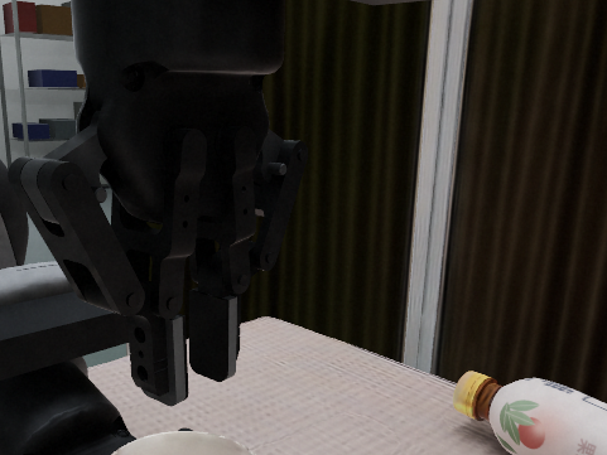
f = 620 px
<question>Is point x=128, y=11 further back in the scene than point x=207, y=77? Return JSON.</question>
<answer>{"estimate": false}</answer>
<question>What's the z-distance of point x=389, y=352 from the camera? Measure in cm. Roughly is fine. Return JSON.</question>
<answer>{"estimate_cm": 92}</answer>
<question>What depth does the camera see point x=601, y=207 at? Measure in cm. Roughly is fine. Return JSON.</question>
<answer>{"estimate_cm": 72}</answer>
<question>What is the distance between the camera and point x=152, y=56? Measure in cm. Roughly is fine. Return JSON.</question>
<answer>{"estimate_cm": 19}</answer>
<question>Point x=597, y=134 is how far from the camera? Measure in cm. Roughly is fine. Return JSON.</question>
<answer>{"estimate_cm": 72}</answer>
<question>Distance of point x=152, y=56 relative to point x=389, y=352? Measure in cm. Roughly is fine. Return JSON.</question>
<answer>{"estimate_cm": 79}</answer>
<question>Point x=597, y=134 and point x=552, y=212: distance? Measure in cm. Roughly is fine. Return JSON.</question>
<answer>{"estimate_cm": 10}</answer>
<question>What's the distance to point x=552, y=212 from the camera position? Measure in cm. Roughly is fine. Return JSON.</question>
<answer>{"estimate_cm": 76}</answer>
